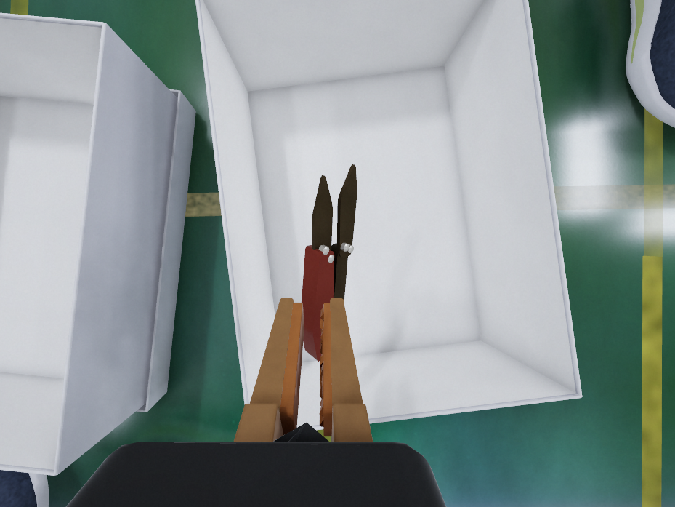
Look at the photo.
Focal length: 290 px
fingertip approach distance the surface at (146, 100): 20 cm
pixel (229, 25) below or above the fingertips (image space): above
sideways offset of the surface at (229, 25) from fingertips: 7 cm to the left
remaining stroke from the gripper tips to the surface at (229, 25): 22 cm
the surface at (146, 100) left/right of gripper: left
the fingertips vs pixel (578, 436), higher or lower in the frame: higher
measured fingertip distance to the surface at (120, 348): 23 cm
